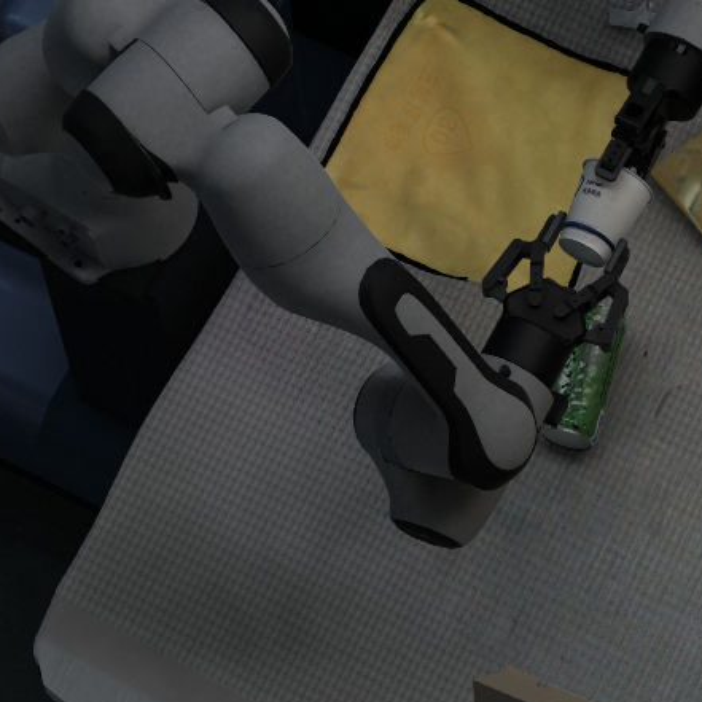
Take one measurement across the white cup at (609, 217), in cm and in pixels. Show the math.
True size ≈ 6.0 cm
Edge pixels: (571, 203), (631, 226)
Apparent size = √((631 - 571)² + (226 - 203)²) = 64 px
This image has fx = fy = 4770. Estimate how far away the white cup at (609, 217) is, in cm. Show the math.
Depth = focal length · true size / apparent size = 4770 · 6.0 / 64 = 447.2 cm
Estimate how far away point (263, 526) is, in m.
4.675
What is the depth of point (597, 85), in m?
4.838
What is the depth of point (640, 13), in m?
4.832
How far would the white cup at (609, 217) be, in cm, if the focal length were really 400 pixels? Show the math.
Depth = focal length · true size / apparent size = 400 · 6.0 / 64 = 37.5 cm
